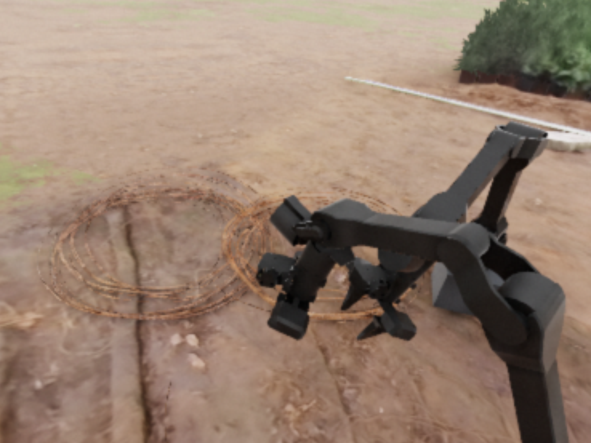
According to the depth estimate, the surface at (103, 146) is 163 cm from the camera.
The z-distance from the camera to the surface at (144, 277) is 96 cm.
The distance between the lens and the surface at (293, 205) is 58 cm.
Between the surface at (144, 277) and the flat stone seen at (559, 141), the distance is 210 cm.
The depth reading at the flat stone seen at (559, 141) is 192 cm.
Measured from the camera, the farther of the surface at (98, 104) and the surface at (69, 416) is the surface at (98, 104).
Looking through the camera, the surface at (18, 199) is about 121 cm away.
